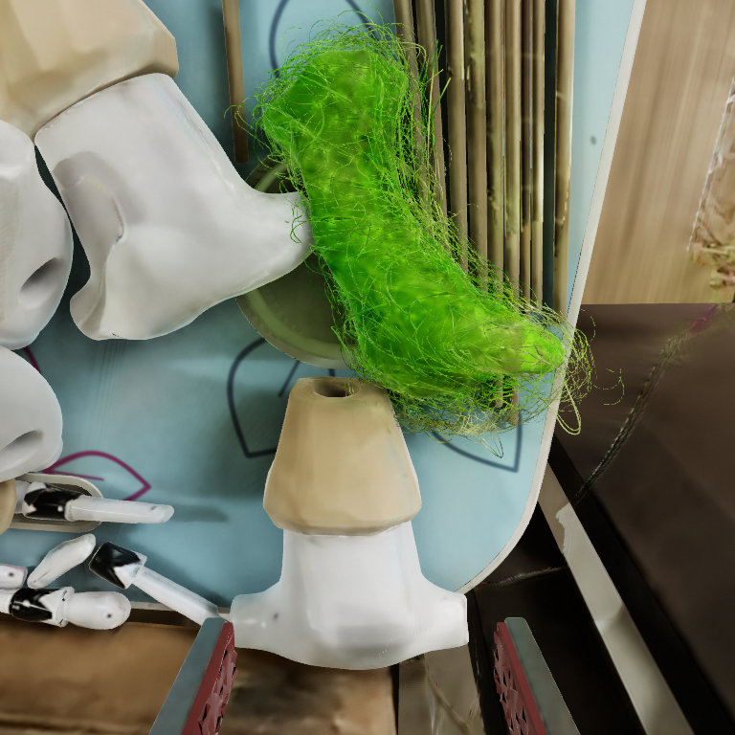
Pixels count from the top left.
how far away is point column 550, row 191 from the camera in this shot
A. 3.8 cm
B. 18.0 cm
C. 8.2 cm
D. 1.7 cm
=> B
how far away is the bamboo rod near column 509, row 210 from the camera in this shot
A. 4.4 cm
B. 8.9 cm
C. 17.7 cm
=> C
how far away is point column 63, row 69 from the camera in this shot
A. 7.3 cm
B. 13.5 cm
=> B
how far away is point column 27, row 364 from the camera in this shot
A. 16.1 cm
B. 29.5 cm
=> A
how far away is point column 556, row 599 from the camera in this shot
A. 31.4 cm
B. 18.1 cm
=> A
how far away is point column 28, row 510 from the camera in this shot
A. 20.6 cm
B. 11.4 cm
=> A
Pick the farther one: point column 608, row 238 or point column 276, row 478.
A. point column 276, row 478
B. point column 608, row 238
=> B
